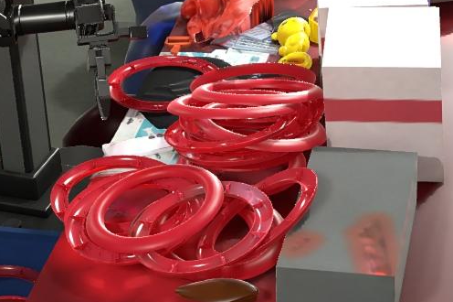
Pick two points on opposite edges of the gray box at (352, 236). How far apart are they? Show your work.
Actual span ~ 25.6 cm
Opposite edges: (288, 231), (409, 242)
Span in pixels = sqrt((409 - 288)**2 + (242 - 231)**2) = 121 px
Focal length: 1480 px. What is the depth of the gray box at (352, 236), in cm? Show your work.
Depth = focal length * actual span / span in pixels = 1480 * 25.6 / 121 = 313.1 cm
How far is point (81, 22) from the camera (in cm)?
362.1
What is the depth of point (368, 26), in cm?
344.1
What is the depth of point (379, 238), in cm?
295.4
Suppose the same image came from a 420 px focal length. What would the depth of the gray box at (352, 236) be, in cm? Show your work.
Depth = focal length * actual span / span in pixels = 420 * 25.6 / 121 = 88.9 cm
